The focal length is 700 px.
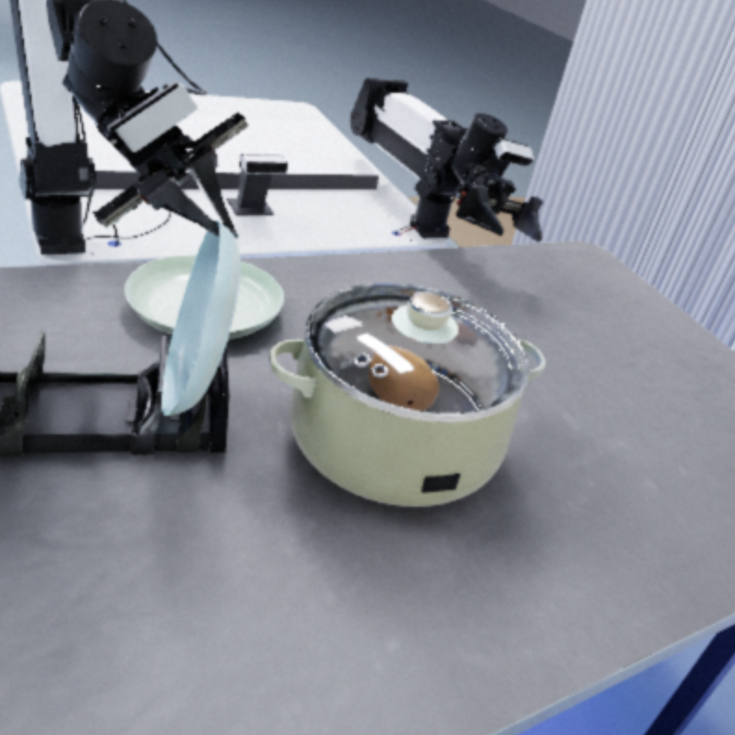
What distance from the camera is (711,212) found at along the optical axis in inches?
73.59

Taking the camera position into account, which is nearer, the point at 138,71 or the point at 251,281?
the point at 138,71

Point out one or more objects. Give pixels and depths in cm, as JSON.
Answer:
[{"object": "blue plate", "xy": [205, 284], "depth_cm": 79.3}, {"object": "black plate rack", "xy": [4, 407], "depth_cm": 74.8}, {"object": "clear steamer lid", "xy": [398, 344], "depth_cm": 68.8}]

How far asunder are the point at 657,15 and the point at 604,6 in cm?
23.5

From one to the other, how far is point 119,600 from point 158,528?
7.8 cm

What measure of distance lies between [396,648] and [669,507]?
0.39m

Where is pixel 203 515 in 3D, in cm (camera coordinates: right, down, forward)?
(-15.1, 13.8, 69.1)

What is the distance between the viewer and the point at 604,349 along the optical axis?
1.06 meters

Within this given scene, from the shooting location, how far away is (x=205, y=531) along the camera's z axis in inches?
26.61

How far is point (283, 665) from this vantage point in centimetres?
58.1

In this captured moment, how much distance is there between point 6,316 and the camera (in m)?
0.89

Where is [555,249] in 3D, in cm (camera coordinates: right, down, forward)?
(37.6, -23.5, 134.0)

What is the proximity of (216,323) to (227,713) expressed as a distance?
12.08 inches

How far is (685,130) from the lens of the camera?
1905 millimetres

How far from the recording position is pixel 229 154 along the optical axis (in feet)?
4.30

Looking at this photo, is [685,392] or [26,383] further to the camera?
[685,392]

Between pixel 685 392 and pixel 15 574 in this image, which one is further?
pixel 685 392

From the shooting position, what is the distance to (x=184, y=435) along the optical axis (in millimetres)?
737
